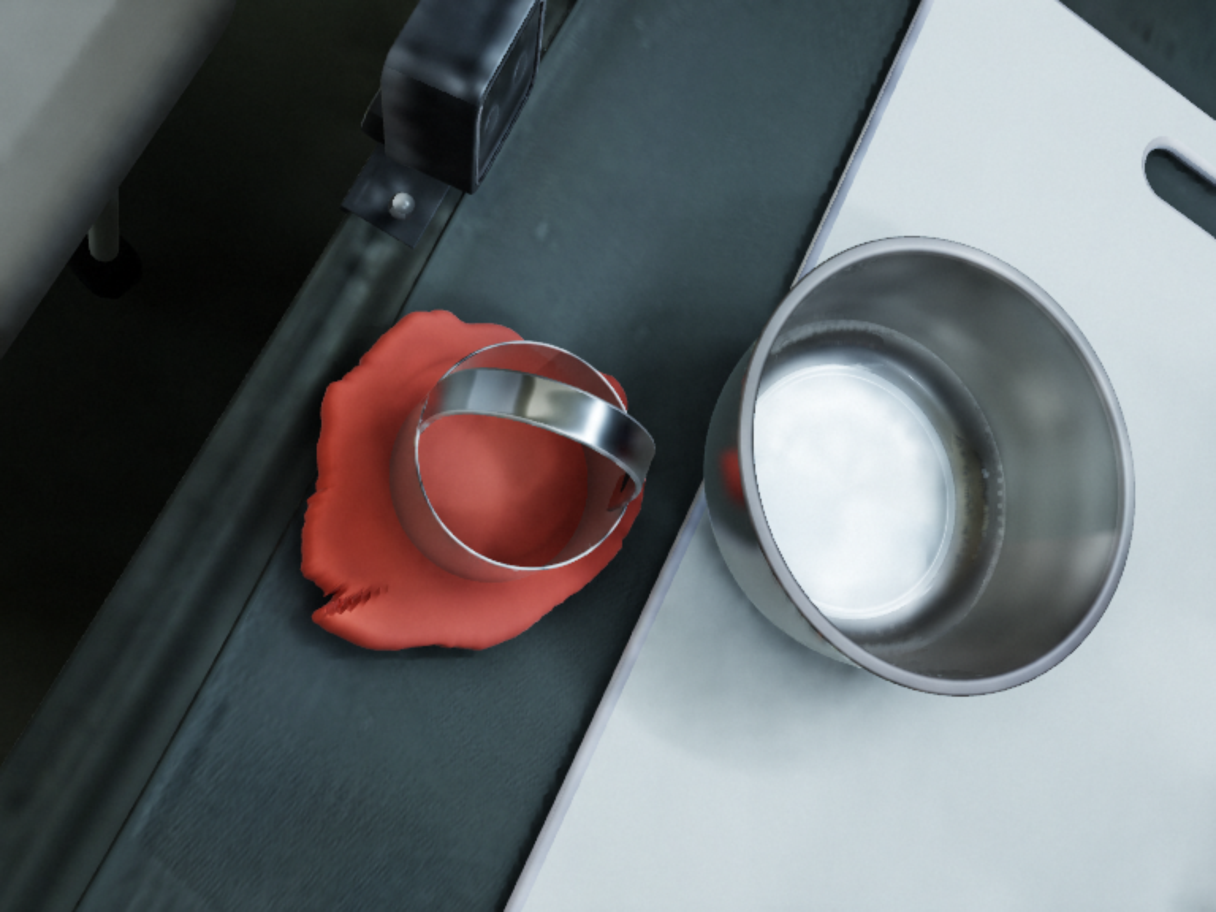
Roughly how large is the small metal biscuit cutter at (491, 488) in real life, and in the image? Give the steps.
Physical size ≈ 6.3 cm
Edge pixels: (424, 556), (603, 377)
Size in pixels = sqrt((603 - 424)^2 + (556 - 377)^2) = 253 px
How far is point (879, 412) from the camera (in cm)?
38.6
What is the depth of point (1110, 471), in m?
0.352
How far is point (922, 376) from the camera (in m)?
0.390
